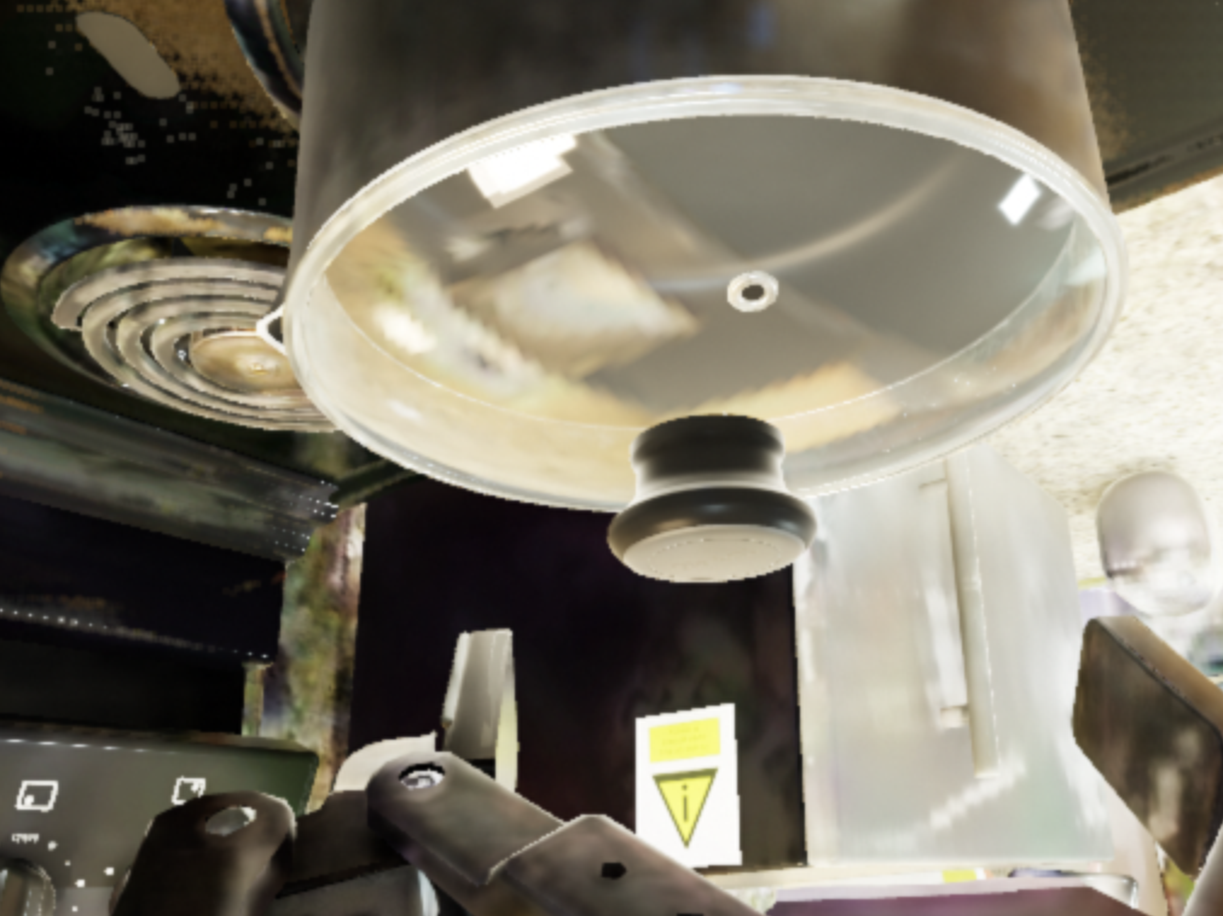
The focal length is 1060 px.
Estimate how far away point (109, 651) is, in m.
0.579
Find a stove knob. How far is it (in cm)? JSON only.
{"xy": [8, 890], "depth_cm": 46.5}
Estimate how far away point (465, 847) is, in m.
0.100
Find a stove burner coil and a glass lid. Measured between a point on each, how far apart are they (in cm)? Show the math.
Stove burner coil: pixel (240, 375), depth ≈ 45.6 cm
Glass lid: pixel (936, 286), depth ≈ 21.9 cm
Offset across the image ≈ 23.8 cm
Depth offset = 45.6 - 21.9 = 23.7 cm
Total distance = √(offset across the image² + depth offset²) = √(23.8² + 23.7²) = 33.6 cm
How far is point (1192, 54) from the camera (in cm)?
32.1
